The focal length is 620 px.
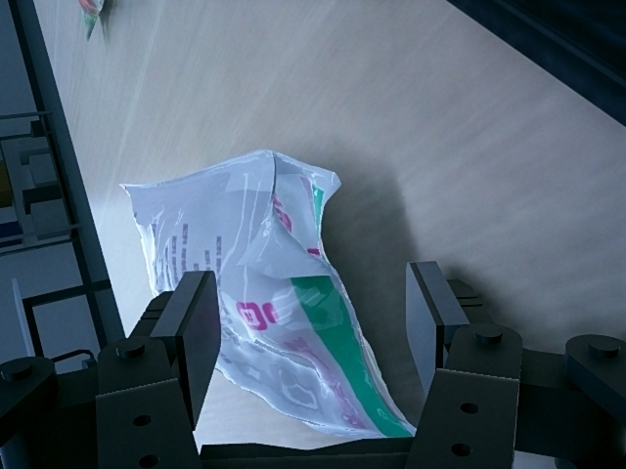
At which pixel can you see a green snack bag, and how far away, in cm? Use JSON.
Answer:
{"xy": [85, 5], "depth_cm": 39.8}

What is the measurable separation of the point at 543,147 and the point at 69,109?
1.901ft

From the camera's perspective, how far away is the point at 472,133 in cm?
13.9

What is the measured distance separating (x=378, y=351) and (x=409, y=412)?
21mm

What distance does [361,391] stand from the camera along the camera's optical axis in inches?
7.14

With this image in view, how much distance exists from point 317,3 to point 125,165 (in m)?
0.30

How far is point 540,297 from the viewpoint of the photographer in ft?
0.43

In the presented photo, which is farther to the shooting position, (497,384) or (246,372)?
(246,372)

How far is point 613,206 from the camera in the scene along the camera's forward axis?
11.2 centimetres

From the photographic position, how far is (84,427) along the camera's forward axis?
0.357 ft

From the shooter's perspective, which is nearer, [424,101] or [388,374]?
[424,101]

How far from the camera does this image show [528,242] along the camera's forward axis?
0.13 meters

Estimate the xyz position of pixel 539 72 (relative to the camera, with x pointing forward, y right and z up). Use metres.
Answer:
(0.120, 0.044, 0.031)

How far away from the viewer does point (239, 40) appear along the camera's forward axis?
23.7 cm

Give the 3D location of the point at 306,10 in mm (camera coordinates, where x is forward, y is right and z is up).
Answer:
(190, -2, 69)

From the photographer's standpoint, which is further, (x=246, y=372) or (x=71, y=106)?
(x=71, y=106)

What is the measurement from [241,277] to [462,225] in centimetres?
7.1

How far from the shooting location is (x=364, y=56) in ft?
0.56
